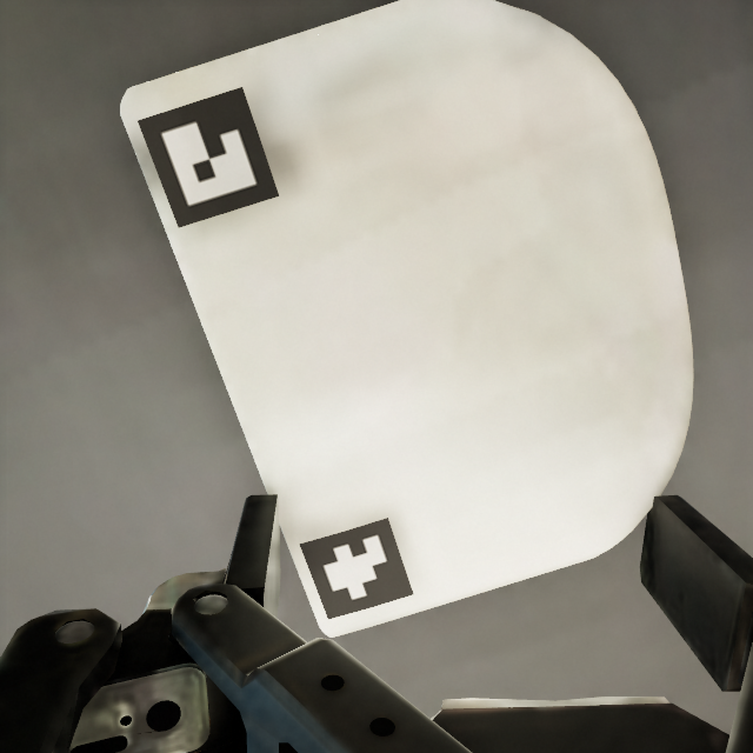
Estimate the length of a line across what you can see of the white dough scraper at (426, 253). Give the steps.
True span ≈ 11.7 cm
Opposite edges: (349, 16), (531, 577)
Apparent span = √((531 − 349)² + (577 − 16)²) = 590 px
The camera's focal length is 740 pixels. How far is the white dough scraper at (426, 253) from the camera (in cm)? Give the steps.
Distance from the camera = focal length × true span / apparent span = 740 × 11.7 / 590 = 14.7 cm
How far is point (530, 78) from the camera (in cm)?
13.2
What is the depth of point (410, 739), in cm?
7.9
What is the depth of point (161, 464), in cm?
19.7
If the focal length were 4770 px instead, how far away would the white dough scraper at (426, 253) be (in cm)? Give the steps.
Distance from the camera = focal length × true span / apparent span = 4770 × 11.7 / 590 = 94.6 cm
